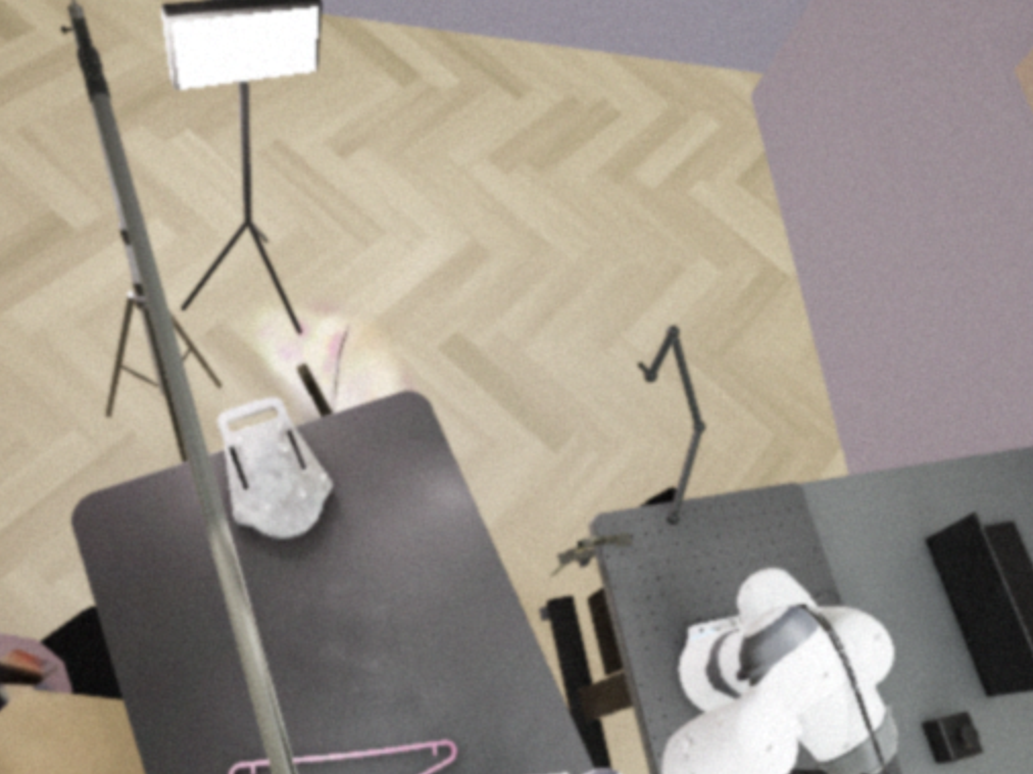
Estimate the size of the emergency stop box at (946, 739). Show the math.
Actual span ≈ 9.7 cm
Opposite edges: (928, 745), (975, 730)
Apparent span = √((975 - 928)² + (745 - 730)²) = 49 px
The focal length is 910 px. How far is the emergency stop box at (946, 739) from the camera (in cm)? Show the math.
Distance from the camera = focal length · actual span / apparent span = 910 · 9.7 / 49 = 180.1 cm
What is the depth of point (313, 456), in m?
1.79
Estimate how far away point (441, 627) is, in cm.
173.5
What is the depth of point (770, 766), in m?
1.06
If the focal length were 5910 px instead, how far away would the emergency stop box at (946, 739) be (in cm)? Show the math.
Distance from the camera = focal length · actual span / apparent span = 5910 · 9.7 / 49 = 1169.9 cm
